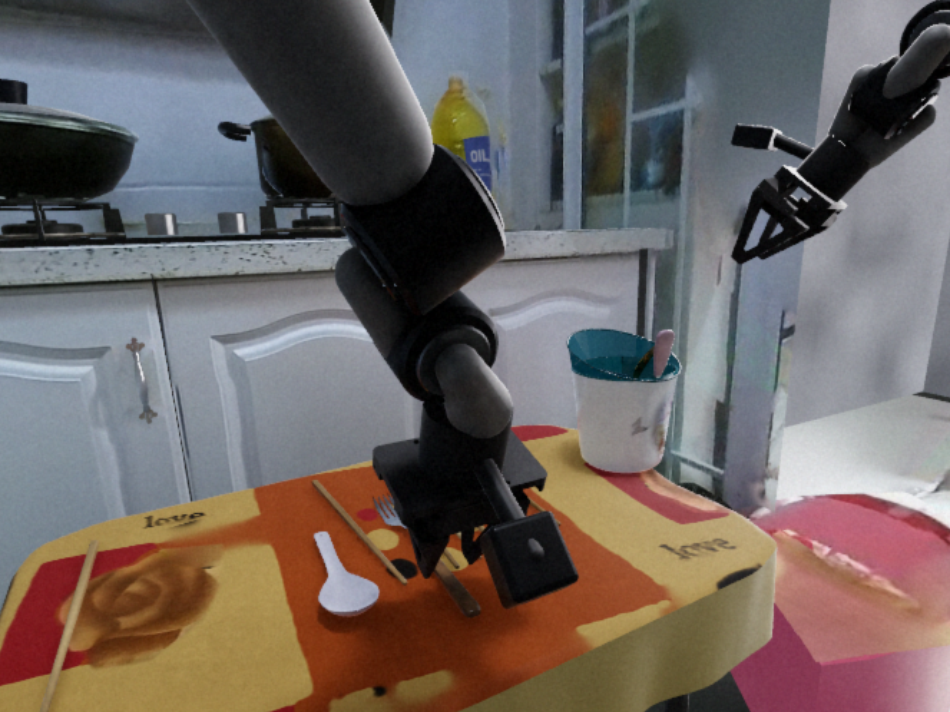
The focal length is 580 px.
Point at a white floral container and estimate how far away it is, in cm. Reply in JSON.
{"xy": [611, 360], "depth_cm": 71.4}
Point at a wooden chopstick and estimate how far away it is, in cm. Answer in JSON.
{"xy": [49, 692], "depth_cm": 35.0}
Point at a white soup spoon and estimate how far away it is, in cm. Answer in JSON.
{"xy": [340, 596], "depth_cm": 43.6}
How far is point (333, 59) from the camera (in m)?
0.213
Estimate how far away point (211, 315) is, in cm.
83.1
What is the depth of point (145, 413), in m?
0.816
